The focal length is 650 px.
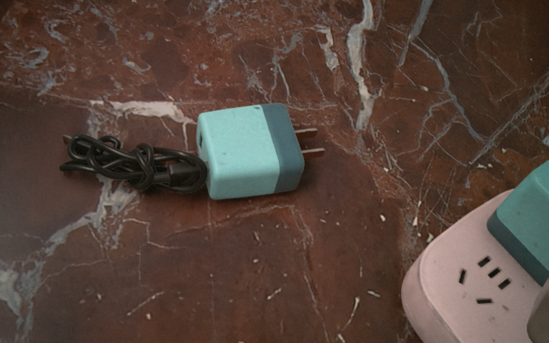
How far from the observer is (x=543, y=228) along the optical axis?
270mm

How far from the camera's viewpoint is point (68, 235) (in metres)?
0.299

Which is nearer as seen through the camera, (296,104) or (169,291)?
(169,291)

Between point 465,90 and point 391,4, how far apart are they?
7.9 centimetres

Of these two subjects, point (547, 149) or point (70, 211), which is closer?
point (70, 211)

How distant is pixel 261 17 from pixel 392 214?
150 mm

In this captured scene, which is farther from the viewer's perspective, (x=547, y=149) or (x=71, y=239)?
(x=547, y=149)

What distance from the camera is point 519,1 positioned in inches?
17.69

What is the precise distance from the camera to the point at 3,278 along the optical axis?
0.283 meters

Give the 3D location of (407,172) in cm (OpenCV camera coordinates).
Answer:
(7.2, 0.1, 35.1)

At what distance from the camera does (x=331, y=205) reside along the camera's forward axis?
0.332 metres

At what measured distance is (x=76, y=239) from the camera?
11.76 inches

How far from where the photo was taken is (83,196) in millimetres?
311

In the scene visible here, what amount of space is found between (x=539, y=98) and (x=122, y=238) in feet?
0.865

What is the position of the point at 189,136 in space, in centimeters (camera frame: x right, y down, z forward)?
(-4.5, -1.9, 34.1)

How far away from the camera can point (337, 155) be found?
35.0 centimetres

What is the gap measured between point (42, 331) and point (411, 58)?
0.261 meters
